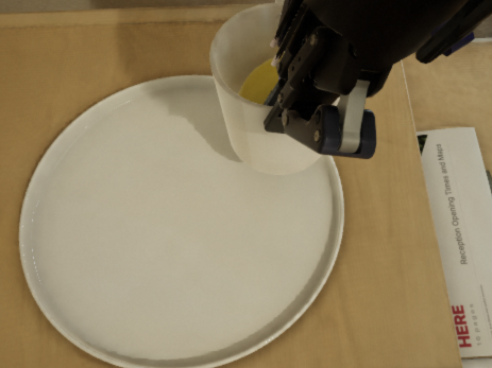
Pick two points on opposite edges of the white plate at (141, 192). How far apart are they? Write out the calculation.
Physical span ≈ 26.7 cm
Opposite edges: (50, 147), (300, 316)
Apparent span = √((300 − 50)² + (316 − 147)²) = 302 px
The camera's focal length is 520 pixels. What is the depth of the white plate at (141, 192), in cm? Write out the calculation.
Depth = focal length × physical span ÷ apparent span = 520 × 26.7 ÷ 302 = 46.0 cm
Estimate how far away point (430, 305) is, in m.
0.414
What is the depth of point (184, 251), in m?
0.431
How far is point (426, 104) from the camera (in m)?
0.550
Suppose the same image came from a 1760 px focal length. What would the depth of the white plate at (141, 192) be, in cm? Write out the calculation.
Depth = focal length × physical span ÷ apparent span = 1760 × 26.7 ÷ 302 = 155.6 cm
